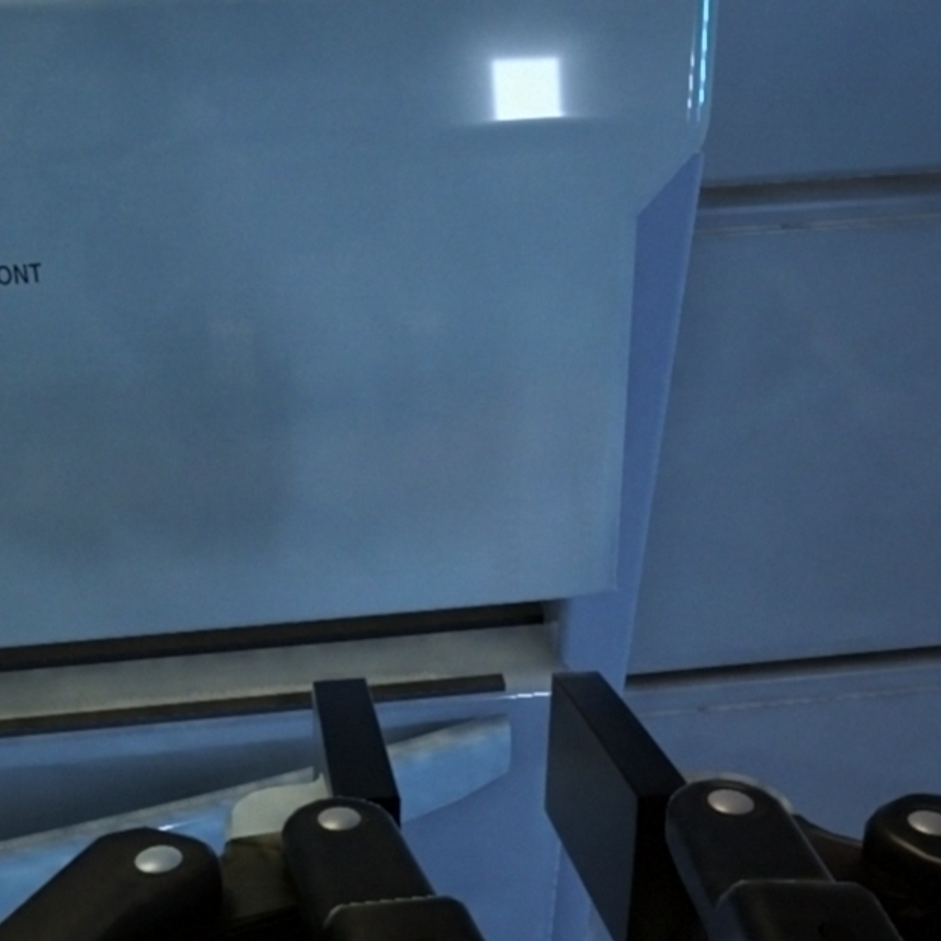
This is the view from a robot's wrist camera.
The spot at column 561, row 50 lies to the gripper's right.
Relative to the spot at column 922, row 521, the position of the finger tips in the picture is lower.
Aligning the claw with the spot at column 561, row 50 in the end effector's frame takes 3 cm right and 9 cm up.
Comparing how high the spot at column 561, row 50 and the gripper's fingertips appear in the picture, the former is higher.
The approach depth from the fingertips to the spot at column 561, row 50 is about 6 cm.
